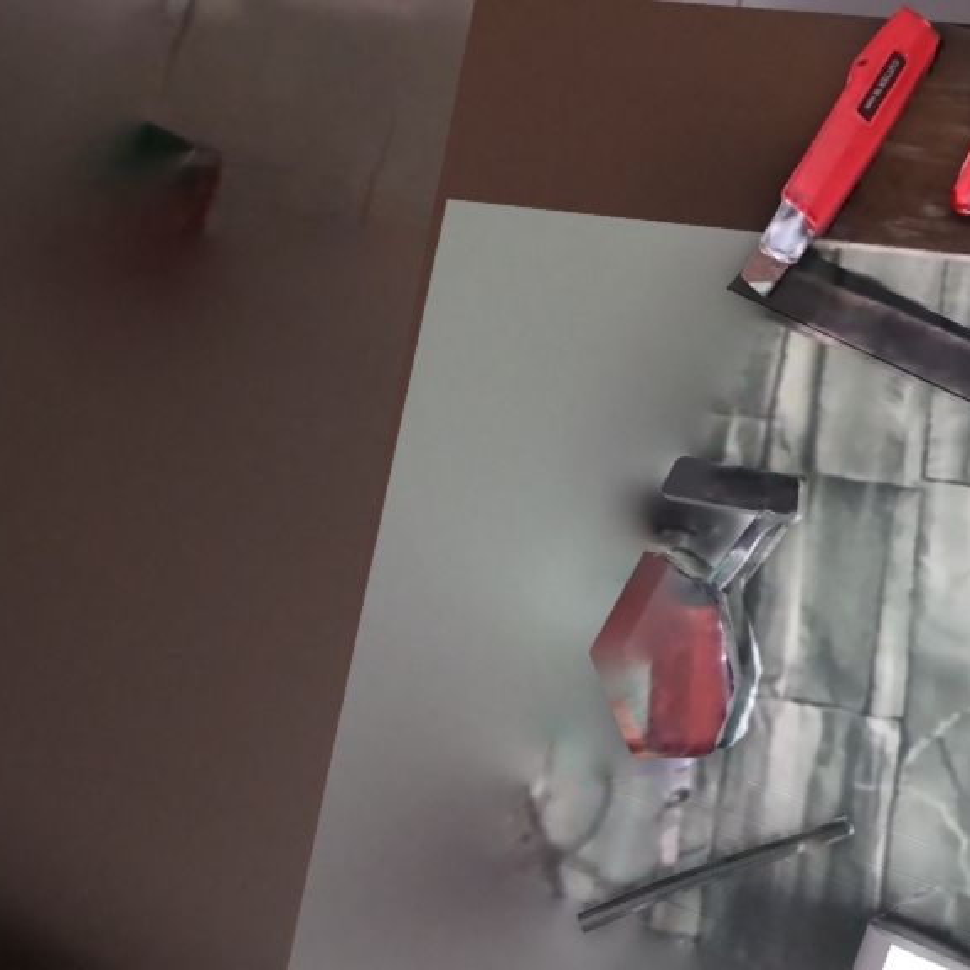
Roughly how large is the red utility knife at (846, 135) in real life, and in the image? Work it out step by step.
True size: about 16.1 cm
Endpoints: (751, 285), (922, 17)
Size in the image = sqrt((922 - 751)^2 + (285 - 17)^2) = 318 px
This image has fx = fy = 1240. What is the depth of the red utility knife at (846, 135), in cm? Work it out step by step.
Depth = focal length * true size / size in the image = 1240 * 16.1 / 318 = 62.8 cm
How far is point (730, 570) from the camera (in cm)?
54.8
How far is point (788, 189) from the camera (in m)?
0.591
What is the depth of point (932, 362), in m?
0.575
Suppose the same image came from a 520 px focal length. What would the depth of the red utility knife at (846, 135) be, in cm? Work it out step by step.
Depth = focal length * true size / size in the image = 520 * 16.1 / 318 = 26.3 cm
